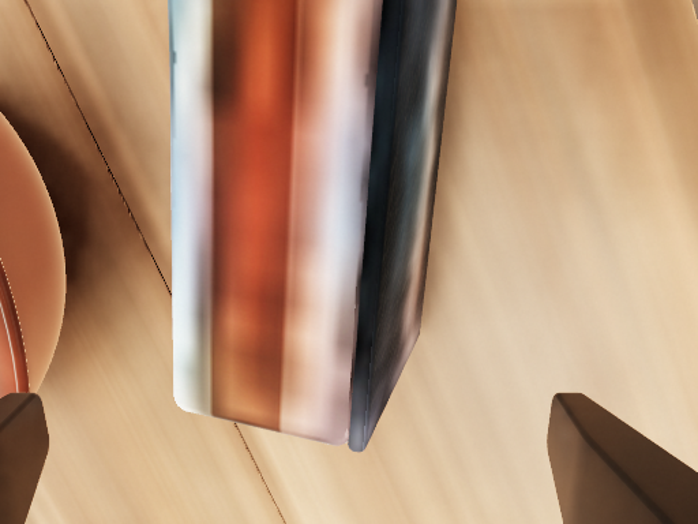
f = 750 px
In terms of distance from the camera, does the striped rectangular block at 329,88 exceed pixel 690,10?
No.
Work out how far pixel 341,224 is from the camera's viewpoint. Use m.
Around 0.125 meters.
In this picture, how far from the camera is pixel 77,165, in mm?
Around 199 millimeters.
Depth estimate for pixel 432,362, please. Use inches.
Around 7.4 inches.
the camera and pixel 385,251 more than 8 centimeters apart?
Yes.
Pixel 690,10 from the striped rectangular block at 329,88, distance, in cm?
Around 7.9 centimeters.
